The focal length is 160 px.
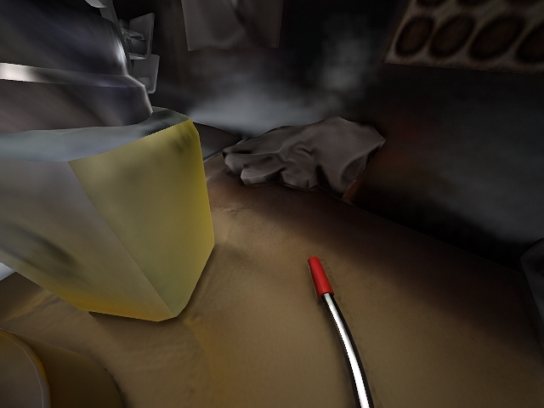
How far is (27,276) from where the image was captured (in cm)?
5.3

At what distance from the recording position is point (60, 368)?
4.5cm

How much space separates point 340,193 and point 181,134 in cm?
15.8

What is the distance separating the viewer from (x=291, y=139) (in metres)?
0.182

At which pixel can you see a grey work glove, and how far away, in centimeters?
(303, 159), 17.6 centimeters

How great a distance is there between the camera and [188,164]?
0.060 m

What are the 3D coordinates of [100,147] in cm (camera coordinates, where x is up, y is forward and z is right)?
(1.2, 3.3, -3.6)

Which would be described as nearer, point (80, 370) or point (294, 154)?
point (80, 370)

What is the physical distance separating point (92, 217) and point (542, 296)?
9.57 inches

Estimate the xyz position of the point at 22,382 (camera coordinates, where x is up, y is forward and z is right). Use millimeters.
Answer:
(-42, 38, -59)

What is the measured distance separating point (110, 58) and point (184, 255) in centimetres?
6.4

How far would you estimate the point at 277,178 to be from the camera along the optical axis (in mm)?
191

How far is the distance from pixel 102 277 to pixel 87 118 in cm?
4.4

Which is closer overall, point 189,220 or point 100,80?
point 100,80

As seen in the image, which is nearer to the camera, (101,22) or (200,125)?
(101,22)

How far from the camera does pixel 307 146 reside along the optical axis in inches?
7.19

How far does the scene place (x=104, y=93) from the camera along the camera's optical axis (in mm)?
36

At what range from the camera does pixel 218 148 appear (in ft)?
0.626

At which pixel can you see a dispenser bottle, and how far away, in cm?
(117,188), 3.5 cm
